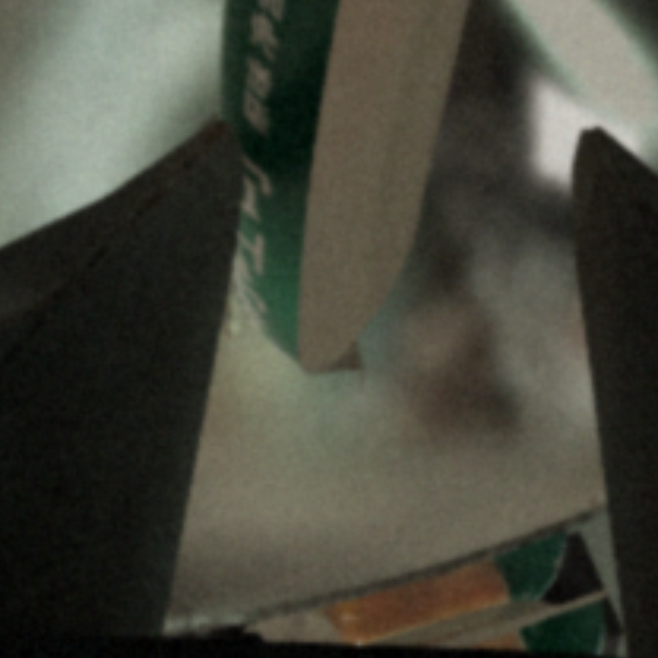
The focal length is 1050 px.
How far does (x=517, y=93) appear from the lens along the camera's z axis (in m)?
0.274

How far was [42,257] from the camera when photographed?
0.316 feet

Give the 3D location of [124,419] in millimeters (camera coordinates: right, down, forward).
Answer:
(-20, 8, 108)

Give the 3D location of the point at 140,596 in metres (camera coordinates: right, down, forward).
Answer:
(-0.020, 0.028, 0.121)

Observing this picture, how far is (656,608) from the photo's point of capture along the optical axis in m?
0.110

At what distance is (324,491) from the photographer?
0.271 meters

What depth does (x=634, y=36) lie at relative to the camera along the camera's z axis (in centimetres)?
26.0

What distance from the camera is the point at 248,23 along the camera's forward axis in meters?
0.130

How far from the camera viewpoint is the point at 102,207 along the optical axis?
109mm

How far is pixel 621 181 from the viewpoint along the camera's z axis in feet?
0.384

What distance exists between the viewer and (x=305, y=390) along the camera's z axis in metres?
0.276

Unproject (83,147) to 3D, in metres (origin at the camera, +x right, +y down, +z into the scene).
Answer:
(-0.056, -0.042, 0.242)
